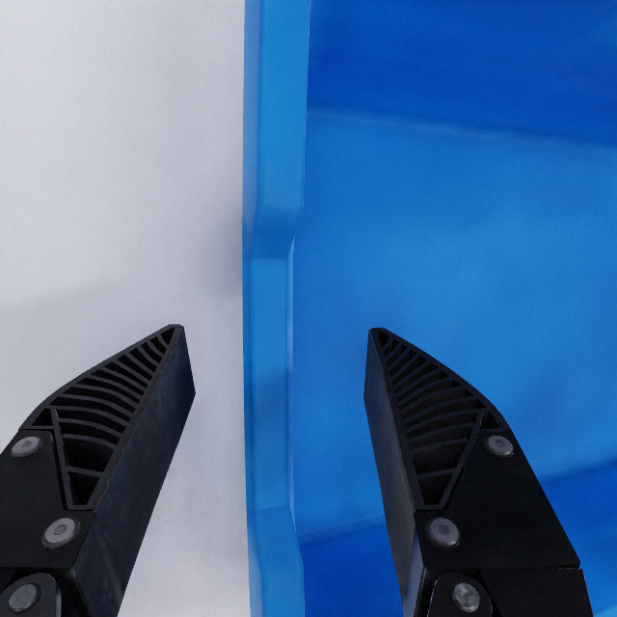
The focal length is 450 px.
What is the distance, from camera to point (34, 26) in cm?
14.5

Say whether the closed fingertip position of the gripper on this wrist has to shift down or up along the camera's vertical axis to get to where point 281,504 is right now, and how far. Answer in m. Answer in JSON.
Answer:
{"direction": "down", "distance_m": 0.038}

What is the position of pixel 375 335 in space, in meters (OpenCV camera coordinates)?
(0.019, 0.008, 0.125)

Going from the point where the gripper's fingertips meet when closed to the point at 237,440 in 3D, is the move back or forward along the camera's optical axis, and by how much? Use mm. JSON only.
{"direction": "forward", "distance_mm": 49}

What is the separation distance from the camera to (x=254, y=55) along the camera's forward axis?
0.324 feet

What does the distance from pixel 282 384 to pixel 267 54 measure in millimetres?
77

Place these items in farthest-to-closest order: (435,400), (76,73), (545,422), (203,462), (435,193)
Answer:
(545,422) > (435,193) > (203,462) > (76,73) > (435,400)

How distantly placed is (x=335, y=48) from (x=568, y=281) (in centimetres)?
18.3

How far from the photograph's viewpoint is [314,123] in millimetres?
182

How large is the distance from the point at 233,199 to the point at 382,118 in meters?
0.074

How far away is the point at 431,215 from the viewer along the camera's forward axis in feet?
0.683

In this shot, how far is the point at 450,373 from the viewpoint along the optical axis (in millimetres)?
110

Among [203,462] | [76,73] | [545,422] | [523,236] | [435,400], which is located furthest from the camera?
[545,422]

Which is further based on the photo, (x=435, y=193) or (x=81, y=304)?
(x=435, y=193)

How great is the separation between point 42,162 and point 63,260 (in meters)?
0.033

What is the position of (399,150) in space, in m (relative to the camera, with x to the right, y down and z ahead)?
(0.040, -0.070, 0.198)

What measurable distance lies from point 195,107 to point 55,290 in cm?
8.3

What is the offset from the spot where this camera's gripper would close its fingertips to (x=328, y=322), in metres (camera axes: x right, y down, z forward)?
(0.018, -0.009, 0.056)

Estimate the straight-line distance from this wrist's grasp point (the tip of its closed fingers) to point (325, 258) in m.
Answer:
0.065

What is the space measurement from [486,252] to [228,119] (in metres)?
0.137

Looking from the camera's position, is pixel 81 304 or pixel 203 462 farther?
pixel 203 462

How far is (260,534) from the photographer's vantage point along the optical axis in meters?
0.116

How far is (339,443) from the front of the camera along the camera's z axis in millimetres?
204

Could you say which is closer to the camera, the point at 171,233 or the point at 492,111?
the point at 171,233

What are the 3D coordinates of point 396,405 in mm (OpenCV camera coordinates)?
(20, 22, 100)

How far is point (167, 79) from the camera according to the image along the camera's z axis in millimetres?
162

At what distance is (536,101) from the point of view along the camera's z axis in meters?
0.190
